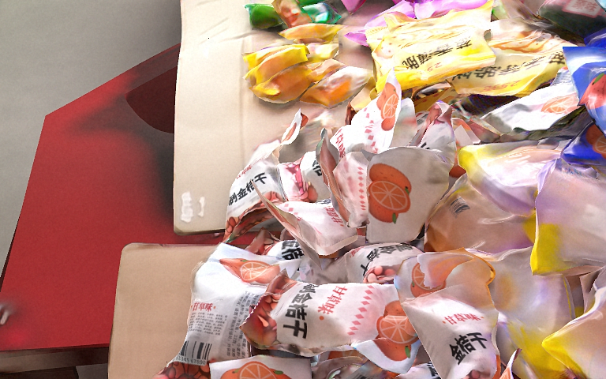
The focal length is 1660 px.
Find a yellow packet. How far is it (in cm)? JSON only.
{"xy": [447, 47], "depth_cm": 152.3}
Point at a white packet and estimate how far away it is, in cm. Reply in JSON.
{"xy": [460, 326], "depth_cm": 117.7}
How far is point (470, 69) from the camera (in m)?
1.480
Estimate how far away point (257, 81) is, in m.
1.630
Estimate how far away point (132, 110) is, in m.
2.205
